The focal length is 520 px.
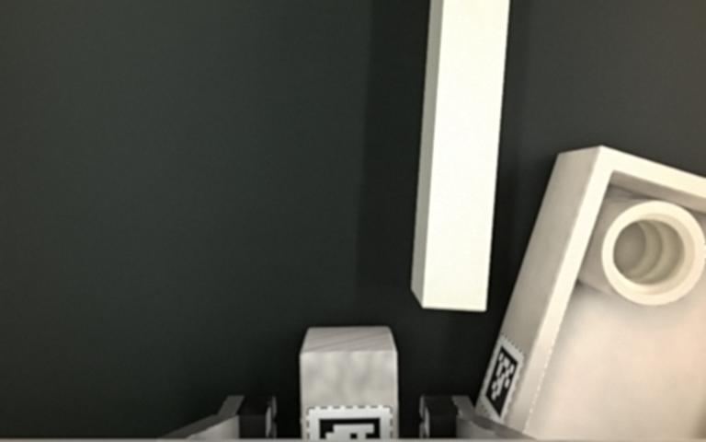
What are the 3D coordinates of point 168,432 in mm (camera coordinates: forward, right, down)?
(194, -69, 79)

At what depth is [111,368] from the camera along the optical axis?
19.2cm

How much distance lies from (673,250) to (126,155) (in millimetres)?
189

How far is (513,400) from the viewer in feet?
0.533

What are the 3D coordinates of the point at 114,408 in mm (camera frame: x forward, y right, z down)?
(193, -89, 70)

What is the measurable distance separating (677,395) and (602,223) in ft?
0.252

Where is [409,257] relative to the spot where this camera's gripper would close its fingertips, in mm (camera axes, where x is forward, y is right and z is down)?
(21, 22, -51)

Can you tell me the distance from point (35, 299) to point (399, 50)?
161mm

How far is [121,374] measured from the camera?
19.2 centimetres

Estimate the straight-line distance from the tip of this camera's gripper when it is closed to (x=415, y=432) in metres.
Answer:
0.038

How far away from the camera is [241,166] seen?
18.8 centimetres

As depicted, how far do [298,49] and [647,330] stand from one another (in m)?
0.160

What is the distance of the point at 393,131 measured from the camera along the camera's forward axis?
0.188 metres

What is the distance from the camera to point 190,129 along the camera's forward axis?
7.37 inches

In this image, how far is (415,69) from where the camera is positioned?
0.186 meters

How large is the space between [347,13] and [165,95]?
7.1cm

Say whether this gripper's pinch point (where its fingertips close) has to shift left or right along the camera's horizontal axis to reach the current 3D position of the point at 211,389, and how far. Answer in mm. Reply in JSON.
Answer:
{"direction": "left", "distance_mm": 51}

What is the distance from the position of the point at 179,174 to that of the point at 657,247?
0.554ft

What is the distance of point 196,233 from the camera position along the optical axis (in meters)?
0.189

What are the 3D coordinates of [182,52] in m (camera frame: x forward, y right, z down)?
(0.186, -0.061, -0.060)

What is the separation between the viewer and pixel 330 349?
164mm
